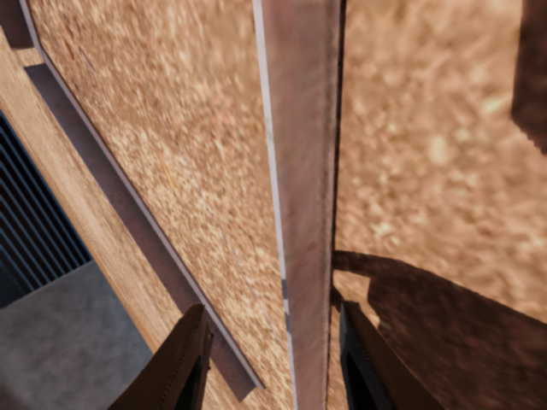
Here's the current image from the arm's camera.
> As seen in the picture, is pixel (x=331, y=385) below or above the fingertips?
Pixel (x=331, y=385) appears below the fingertips in the picture.
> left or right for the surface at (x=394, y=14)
That's right.
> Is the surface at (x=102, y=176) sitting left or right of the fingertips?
Left, that's it.
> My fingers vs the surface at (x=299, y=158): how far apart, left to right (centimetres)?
0.7 cm right, roughly.
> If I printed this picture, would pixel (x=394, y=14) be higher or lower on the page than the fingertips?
Pixel (x=394, y=14) is higher in the picture.
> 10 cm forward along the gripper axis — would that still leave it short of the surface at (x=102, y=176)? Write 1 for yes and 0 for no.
1
